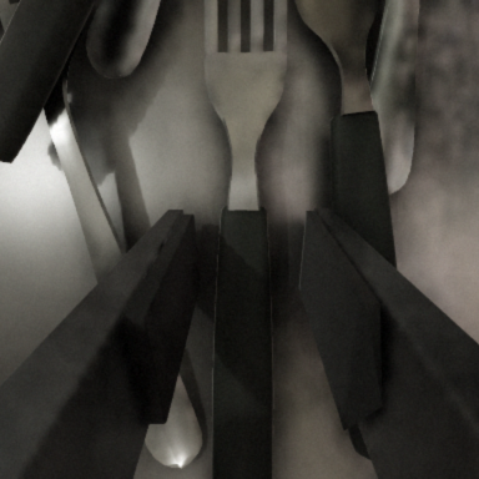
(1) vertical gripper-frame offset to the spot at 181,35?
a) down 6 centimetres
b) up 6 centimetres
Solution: b
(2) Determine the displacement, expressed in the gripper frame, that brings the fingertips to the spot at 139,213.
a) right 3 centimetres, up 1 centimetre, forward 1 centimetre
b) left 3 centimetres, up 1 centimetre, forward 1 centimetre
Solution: b
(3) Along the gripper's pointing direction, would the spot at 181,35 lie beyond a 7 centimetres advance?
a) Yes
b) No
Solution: b
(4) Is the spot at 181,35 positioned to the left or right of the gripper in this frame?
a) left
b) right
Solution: a
